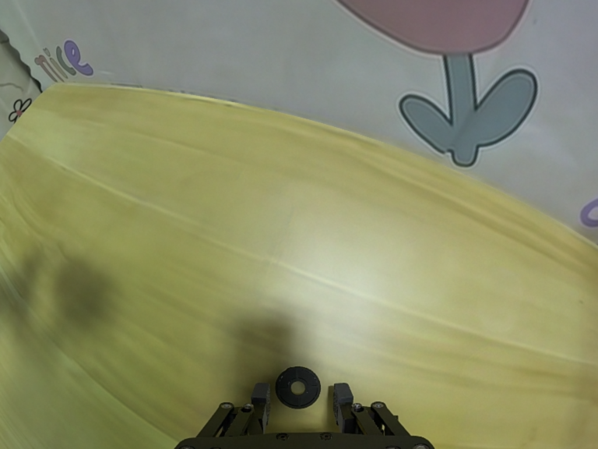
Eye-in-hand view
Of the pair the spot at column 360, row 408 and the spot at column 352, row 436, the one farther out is the spot at column 360, row 408.
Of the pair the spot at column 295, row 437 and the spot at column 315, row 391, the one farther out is the spot at column 315, row 391.
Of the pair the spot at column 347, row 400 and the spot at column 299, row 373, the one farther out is the spot at column 299, row 373.
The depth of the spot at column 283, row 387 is 14 cm.
